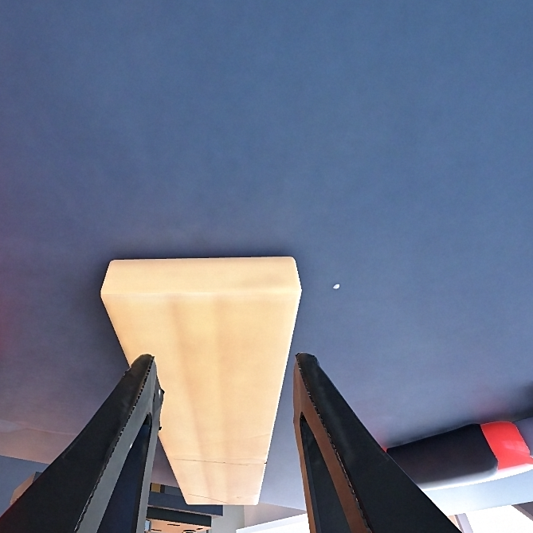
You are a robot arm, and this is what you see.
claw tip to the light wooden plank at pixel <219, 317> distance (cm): 2
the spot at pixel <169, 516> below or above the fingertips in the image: below
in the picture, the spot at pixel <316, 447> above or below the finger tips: below
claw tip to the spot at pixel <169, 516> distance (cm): 37
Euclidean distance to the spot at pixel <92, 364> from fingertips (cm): 10
